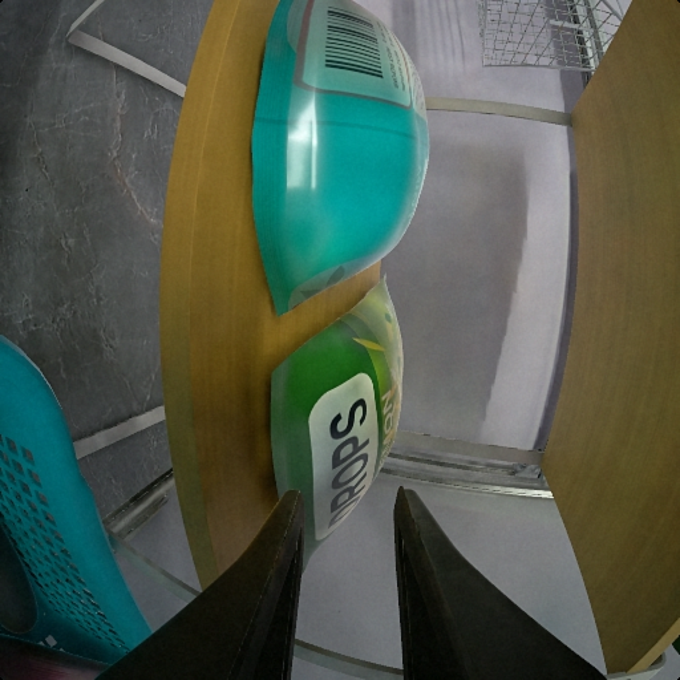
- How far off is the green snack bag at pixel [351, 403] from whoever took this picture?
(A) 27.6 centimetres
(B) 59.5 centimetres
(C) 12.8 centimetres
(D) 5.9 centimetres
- (C)
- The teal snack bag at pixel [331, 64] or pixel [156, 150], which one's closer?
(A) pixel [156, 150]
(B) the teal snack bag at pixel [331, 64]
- (B)
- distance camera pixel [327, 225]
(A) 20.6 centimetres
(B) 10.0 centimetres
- (B)
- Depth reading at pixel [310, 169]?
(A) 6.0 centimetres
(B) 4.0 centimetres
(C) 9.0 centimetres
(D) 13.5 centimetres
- (C)
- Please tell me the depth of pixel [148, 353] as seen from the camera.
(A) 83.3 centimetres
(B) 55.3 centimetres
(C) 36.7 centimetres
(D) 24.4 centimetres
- (D)
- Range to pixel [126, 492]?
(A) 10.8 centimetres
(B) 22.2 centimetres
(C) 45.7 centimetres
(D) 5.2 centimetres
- (B)
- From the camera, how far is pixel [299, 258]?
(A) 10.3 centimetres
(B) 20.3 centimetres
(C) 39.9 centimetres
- (A)
